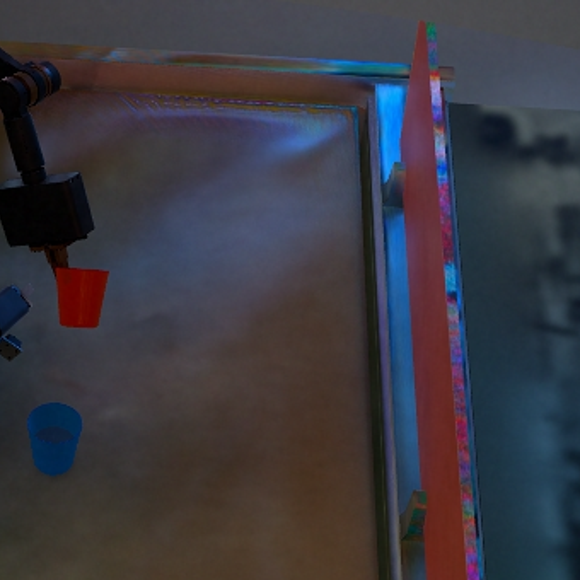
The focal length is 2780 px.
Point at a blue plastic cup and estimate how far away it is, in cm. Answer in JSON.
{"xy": [50, 425], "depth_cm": 402.1}
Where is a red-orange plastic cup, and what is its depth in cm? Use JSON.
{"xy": [82, 304], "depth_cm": 404.3}
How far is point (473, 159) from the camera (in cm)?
454.0
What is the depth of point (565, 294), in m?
4.34
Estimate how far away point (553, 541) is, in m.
3.98
